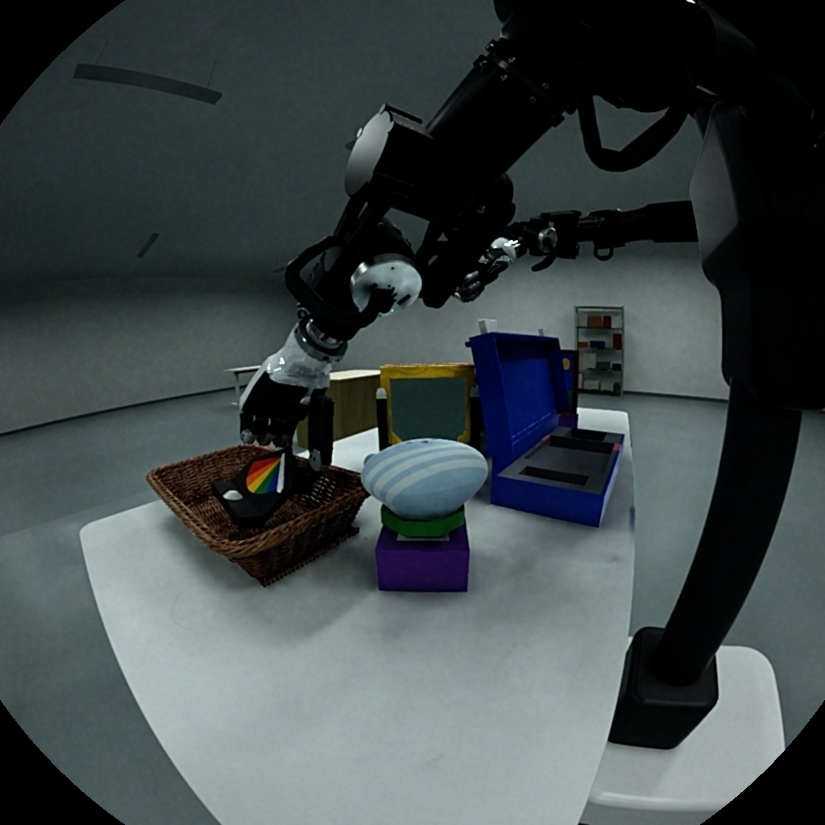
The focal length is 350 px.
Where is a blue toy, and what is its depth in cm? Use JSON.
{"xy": [435, 479], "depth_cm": 24.5}
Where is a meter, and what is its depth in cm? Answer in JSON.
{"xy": [251, 488], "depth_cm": 33.2}
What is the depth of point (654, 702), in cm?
33.7
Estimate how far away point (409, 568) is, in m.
0.264
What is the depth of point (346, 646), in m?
0.207
